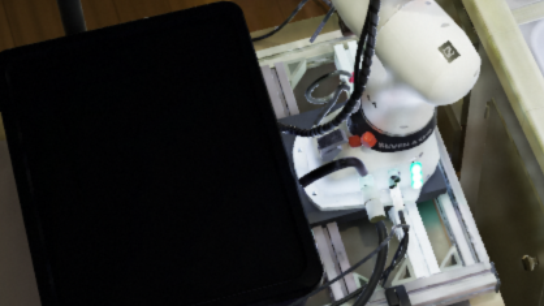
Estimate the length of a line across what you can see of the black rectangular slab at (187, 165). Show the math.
Physical span ≈ 38.8 cm
Endpoints: (20, 207), (283, 141)
Span in the image = √((283 - 20)² + (207 - 141)²) = 271 px
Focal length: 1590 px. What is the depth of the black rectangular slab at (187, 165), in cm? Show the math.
Distance from the camera = focal length × physical span / span in the image = 1590 × 38.8 / 271 = 227.6 cm
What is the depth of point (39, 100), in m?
2.373
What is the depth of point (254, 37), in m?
2.641
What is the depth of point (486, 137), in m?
2.889
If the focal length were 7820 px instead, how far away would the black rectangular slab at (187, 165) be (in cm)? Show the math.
Distance from the camera = focal length × physical span / span in the image = 7820 × 38.8 / 271 = 1119.6 cm
